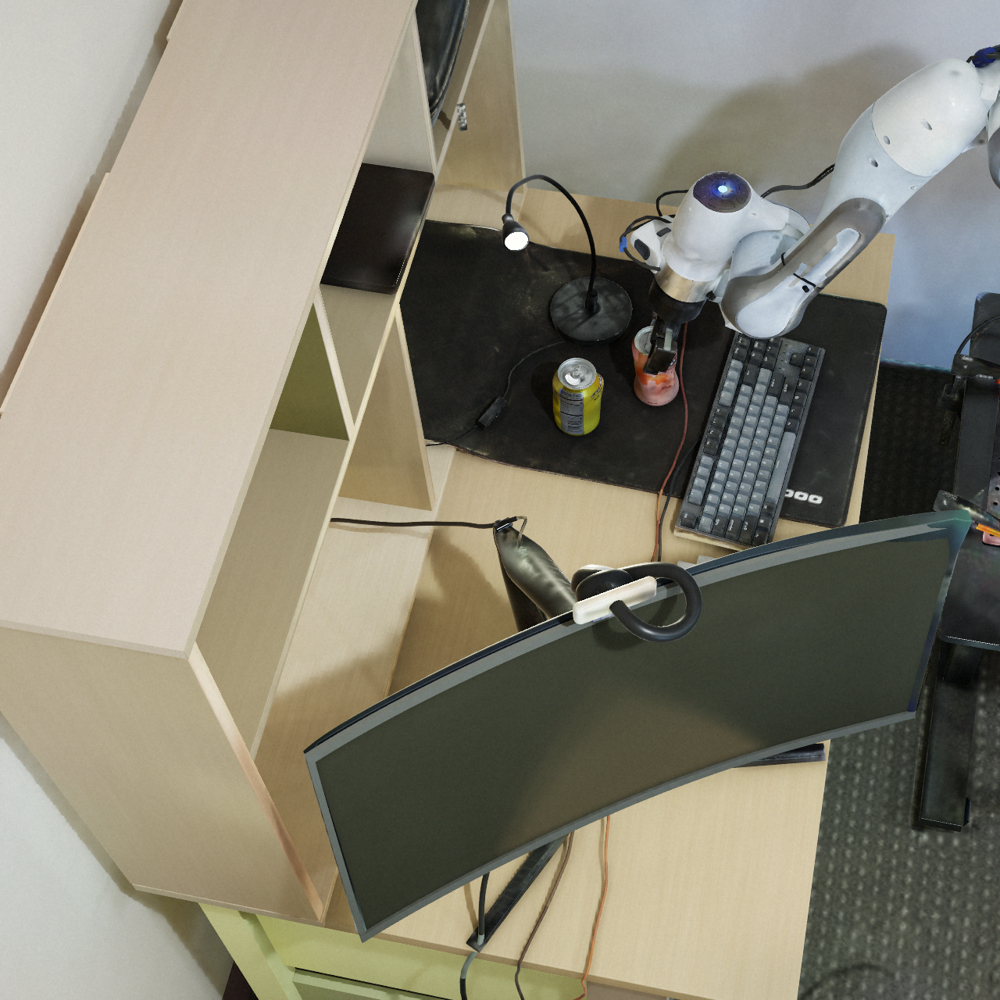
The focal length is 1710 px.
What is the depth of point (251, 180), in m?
1.742
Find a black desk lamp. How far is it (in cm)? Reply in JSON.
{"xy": [591, 316], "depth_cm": 254.6}
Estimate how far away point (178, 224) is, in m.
1.717
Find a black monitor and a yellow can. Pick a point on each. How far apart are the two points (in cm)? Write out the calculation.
Black monitor: at (708, 650), depth ≈ 182.8 cm
Yellow can: at (574, 374), depth ≈ 237.4 cm
Difference across the image ≈ 35.6 cm
Depth difference = 237.4 - 182.8 = 54.6 cm
Straight-line distance = √(difference across the image² + depth difference²) = √(35.6² + 54.6²) = 65.2 cm
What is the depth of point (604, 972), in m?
2.051
